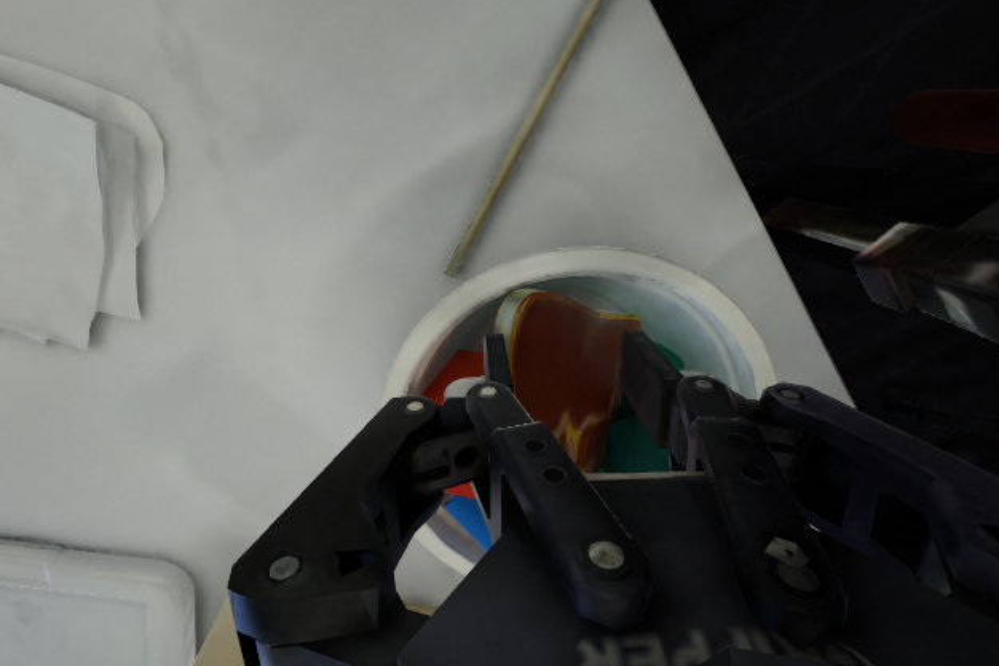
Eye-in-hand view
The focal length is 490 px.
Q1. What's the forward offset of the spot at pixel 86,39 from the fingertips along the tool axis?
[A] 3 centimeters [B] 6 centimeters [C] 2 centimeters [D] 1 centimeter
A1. [B] 6 centimeters

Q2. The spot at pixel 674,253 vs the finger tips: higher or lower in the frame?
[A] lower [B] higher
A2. [B] higher

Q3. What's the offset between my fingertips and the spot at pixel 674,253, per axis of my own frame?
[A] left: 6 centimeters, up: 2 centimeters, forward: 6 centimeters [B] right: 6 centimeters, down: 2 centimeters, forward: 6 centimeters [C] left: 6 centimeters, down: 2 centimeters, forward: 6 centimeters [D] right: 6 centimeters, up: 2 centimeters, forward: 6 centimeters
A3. [D] right: 6 centimeters, up: 2 centimeters, forward: 6 centimeters

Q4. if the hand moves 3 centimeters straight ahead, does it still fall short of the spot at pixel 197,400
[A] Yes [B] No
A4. [A] Yes

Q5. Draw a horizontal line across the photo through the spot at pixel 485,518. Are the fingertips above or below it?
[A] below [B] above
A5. [B] above

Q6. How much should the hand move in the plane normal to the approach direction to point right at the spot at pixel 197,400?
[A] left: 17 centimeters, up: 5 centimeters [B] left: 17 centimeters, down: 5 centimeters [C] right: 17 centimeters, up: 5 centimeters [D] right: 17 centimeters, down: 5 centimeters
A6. [B] left: 17 centimeters, down: 5 centimeters

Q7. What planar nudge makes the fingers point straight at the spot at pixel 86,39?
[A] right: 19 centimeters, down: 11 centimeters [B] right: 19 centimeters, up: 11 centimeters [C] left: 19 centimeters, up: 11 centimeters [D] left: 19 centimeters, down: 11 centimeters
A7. [C] left: 19 centimeters, up: 11 centimeters

